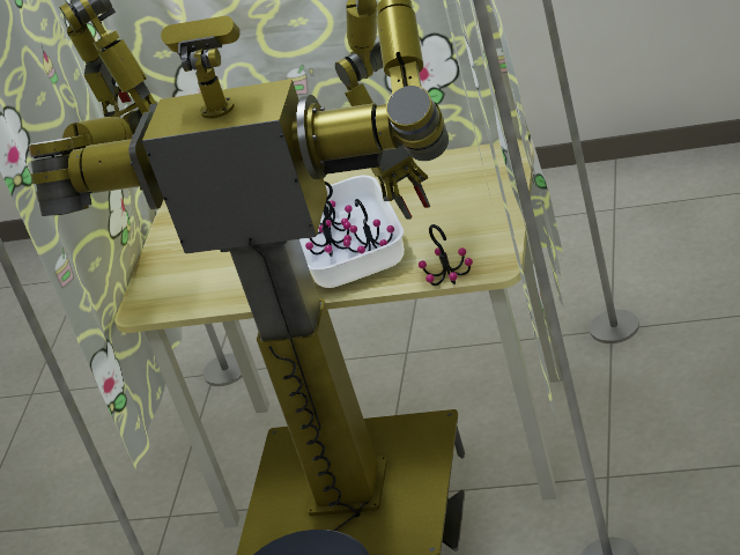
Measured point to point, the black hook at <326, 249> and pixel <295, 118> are 0.6 m apart.
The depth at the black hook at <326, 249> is 4.0 m.
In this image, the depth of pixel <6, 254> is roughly 3.7 m.
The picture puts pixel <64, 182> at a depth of 3.6 m.
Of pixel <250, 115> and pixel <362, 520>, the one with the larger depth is pixel <362, 520>.
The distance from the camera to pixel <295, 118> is 3.5 m.
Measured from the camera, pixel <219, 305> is 4.0 m away.
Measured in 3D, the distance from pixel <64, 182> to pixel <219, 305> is 0.6 m.
